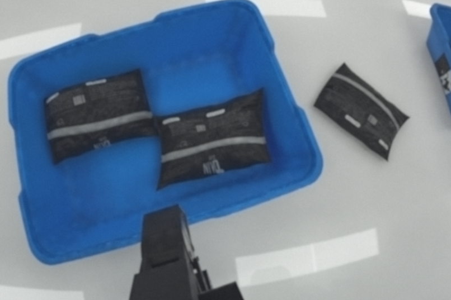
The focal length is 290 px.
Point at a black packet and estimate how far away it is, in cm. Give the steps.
Pixel: (227, 135)
Endpoints: (161, 151), (262, 126)
Size in pixels = sqrt((262 - 161)^2 + (151 - 126)^2) = 104 px
Physical size: about 12.0 cm
Distance = focal length * physical size / size in pixels = 290 * 12.0 / 104 = 33.5 cm
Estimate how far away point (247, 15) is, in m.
0.34
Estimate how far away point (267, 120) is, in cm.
35.1
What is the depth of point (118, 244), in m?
0.24
